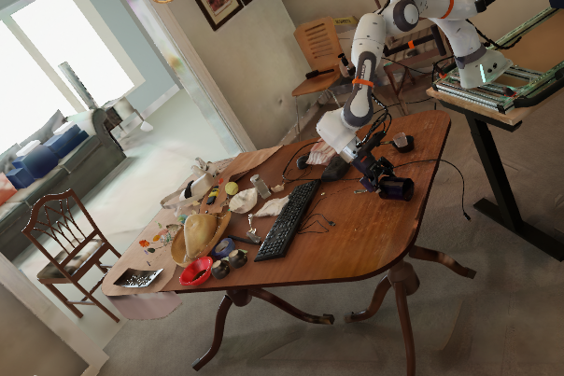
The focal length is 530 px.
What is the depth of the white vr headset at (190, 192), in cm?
257.1
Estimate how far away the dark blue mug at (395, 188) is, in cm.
186.4
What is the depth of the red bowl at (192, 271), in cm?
199.4
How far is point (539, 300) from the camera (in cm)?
225.6
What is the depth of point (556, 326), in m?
2.126
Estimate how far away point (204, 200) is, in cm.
255.4
